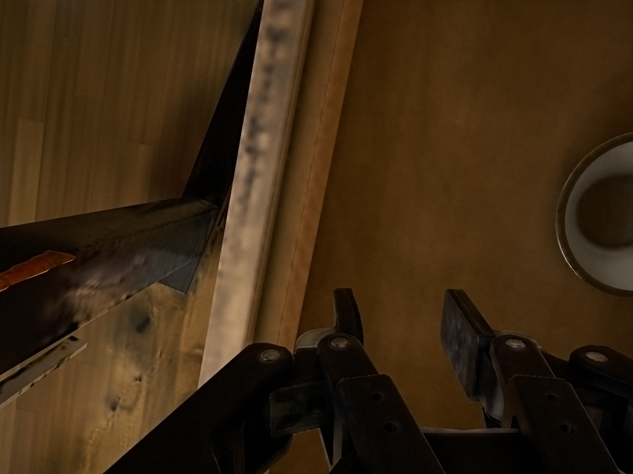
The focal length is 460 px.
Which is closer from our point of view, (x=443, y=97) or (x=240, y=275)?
(x=240, y=275)

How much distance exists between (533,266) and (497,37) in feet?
0.70

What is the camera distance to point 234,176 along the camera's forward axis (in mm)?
191

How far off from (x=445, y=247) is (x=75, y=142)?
2.627 ft

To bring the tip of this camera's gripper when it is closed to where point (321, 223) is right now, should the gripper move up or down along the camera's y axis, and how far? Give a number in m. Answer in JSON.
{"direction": "up", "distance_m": 0.041}

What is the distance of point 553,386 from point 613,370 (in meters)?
0.03

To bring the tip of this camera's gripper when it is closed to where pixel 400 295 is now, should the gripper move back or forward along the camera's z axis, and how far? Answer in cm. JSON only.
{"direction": "forward", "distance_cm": 28.6}

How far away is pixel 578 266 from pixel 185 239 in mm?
520

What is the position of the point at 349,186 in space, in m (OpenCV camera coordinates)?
(0.032, -0.048, 0.443)

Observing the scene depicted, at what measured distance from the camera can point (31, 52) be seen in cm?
90.6

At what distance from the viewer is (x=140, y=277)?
1.872ft

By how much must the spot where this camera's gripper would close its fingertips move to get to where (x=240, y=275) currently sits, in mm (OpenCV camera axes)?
(-62, -11, 27)

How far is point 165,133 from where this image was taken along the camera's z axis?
2.993 feet

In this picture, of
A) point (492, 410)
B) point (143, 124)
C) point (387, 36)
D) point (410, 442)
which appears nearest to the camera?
point (410, 442)

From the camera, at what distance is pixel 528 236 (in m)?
0.44

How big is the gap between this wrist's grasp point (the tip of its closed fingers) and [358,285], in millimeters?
288

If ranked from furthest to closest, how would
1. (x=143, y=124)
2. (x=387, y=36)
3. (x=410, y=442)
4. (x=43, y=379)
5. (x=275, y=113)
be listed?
(x=43, y=379) > (x=143, y=124) > (x=387, y=36) > (x=275, y=113) > (x=410, y=442)

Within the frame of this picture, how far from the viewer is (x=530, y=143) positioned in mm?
426

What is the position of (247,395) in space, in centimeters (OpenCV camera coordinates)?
(-1.5, 3.5, 10.2)

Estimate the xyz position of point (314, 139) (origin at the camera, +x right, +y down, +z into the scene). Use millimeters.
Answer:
(-1, -43, 203)

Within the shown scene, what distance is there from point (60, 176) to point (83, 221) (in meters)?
0.57

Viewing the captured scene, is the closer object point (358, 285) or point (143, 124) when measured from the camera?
point (358, 285)

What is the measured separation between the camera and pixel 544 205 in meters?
0.43

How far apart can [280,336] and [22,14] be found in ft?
3.25

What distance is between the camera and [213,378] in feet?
0.35

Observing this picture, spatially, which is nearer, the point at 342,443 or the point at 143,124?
the point at 342,443

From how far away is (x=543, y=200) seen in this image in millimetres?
433
